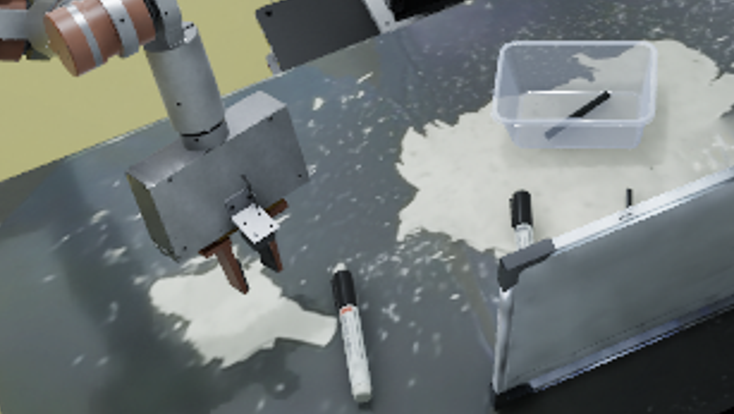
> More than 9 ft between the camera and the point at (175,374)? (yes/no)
No
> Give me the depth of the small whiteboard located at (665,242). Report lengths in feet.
About 4.7 ft.
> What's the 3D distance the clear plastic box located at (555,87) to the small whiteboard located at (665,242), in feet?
Best guess: 1.4 ft.
